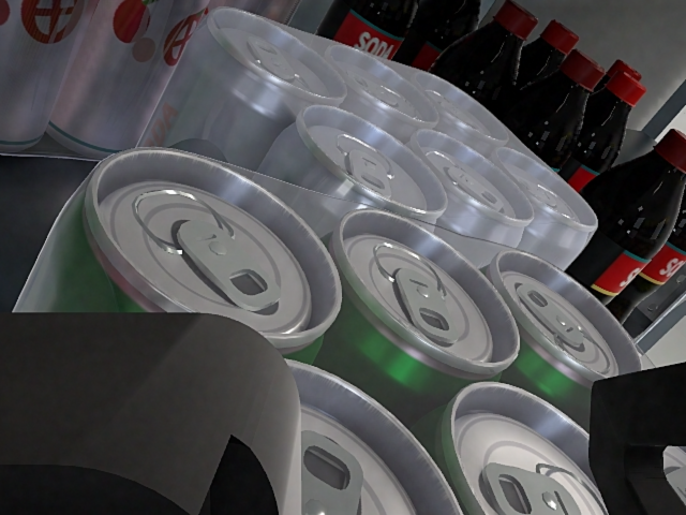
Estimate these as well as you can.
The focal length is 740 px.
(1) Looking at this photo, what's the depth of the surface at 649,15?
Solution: 1.32 m
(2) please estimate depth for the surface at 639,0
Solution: 1.23 m
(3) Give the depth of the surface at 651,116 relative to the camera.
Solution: 1.87 m
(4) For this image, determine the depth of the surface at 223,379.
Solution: 0.03 m
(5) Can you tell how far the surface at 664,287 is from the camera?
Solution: 0.70 m
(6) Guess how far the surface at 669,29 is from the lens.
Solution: 1.46 m
